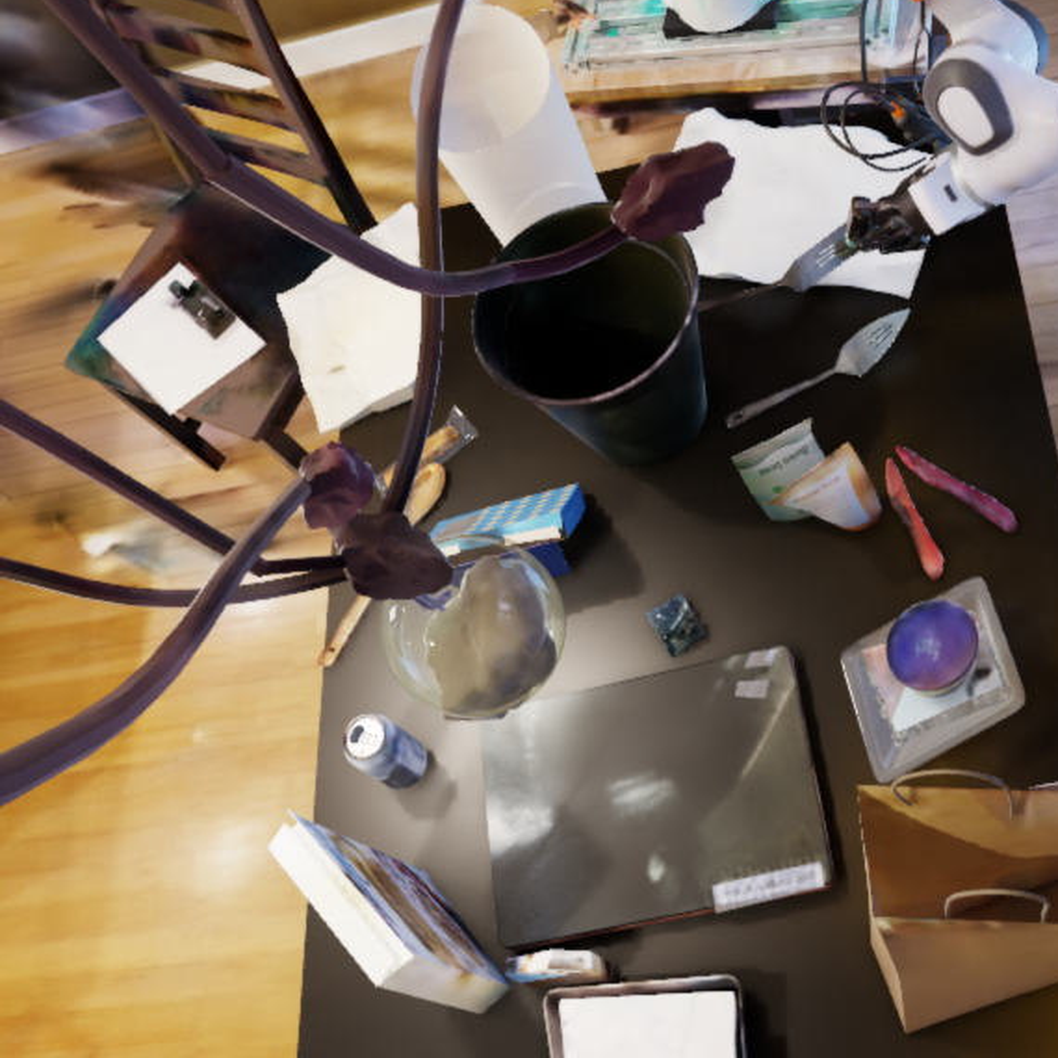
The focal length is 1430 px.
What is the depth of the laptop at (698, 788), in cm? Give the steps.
Real size ≈ 38.7 cm
Edges: (488, 829), (814, 766)
Size in pixels = √((814 - 488)² + (829 - 766)²) = 332 px
Distance from the camera = focal length × real size / size in pixels = 1430 × 38.7 / 332 = 166.7 cm
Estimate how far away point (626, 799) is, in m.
1.638
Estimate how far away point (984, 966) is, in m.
1.362
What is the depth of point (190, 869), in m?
2.648
